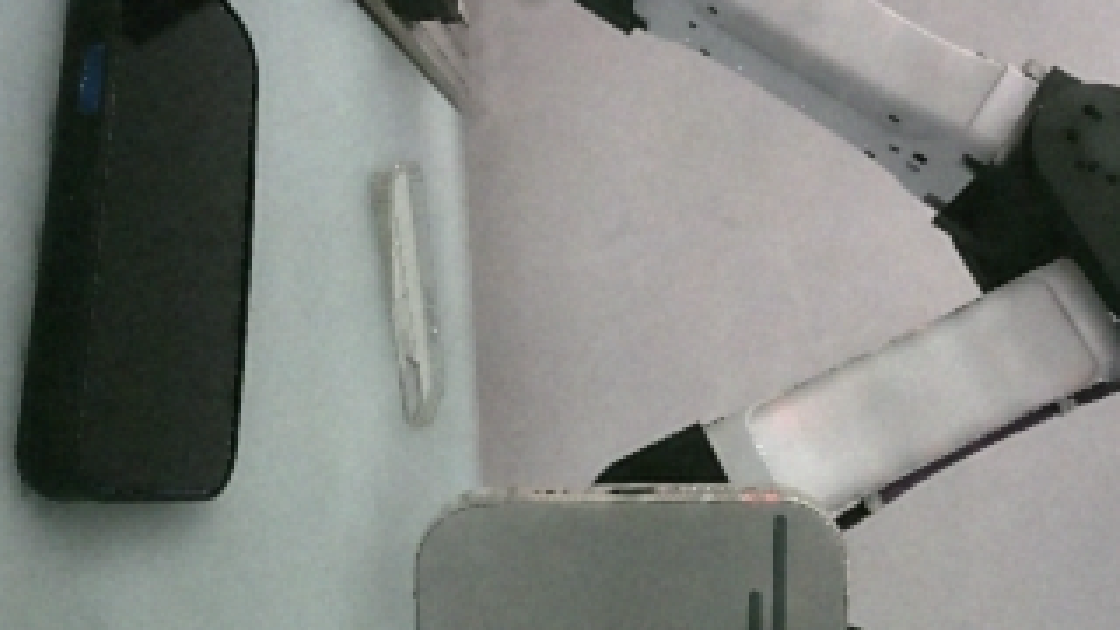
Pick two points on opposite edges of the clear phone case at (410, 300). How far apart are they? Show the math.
True size ≈ 15.1 cm
Edge pixels: (396, 165), (424, 430)
Apparent size = √((424 - 396)² + (430 - 165)²) = 266 px
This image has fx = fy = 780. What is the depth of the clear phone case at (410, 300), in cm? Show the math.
Distance from the camera = focal length · true size / apparent size = 780 · 15.1 / 266 = 44.3 cm
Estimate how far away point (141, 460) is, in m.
0.189
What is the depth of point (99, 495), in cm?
17.2
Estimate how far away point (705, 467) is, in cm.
31.2
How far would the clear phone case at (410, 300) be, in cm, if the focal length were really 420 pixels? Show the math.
Distance from the camera = focal length · true size / apparent size = 420 · 15.1 / 266 = 23.8 cm
